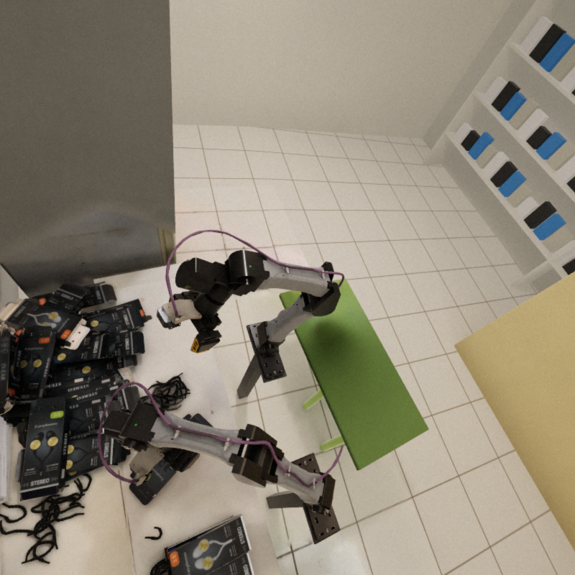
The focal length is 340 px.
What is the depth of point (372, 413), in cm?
133.7
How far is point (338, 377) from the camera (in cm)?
137.3
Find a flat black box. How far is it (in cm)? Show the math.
Position in the image: (54, 317)
Opposite edges: (1, 309), (85, 336)
Apparent span = √((85 − 1)² + (336 − 309)²) = 88 px
True span ≈ 23.0 cm
Depth = focal length × true span / apparent span = 340 × 23.0 / 88 = 88.9 cm
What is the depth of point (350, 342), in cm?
148.2
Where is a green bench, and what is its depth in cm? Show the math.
Position in the image: (357, 359)
Opposite edges: (309, 397), (388, 354)
Apparent span = √((388 − 309)² + (397 − 354)²) = 90 px
True span ≈ 40.4 cm
Depth = focal length × true span / apparent span = 340 × 40.4 / 90 = 152.6 cm
